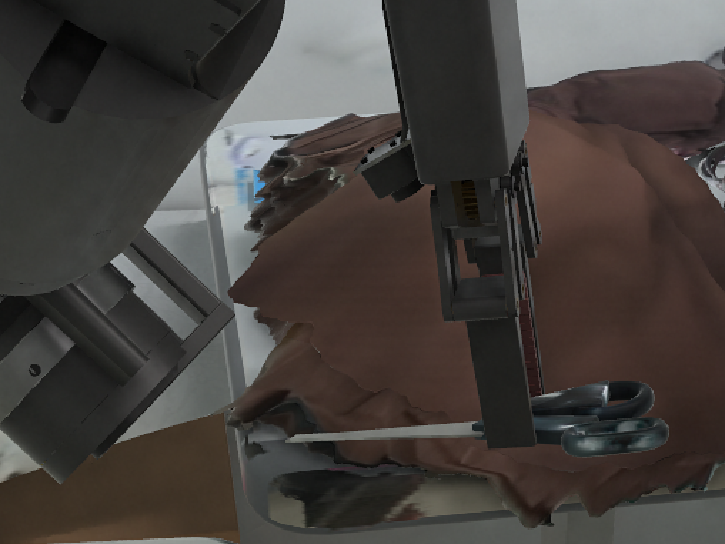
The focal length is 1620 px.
> How far into the scene is the black handled scissors @ column 612, row 430, counting from the camera?
754 millimetres.
> For this image, determine the depth of the spot at pixel column 578, row 346.
891 millimetres.
> What's the 3D distance the black handled scissors @ column 612, row 430 to the spot at pixel column 261, row 237?
392 millimetres.
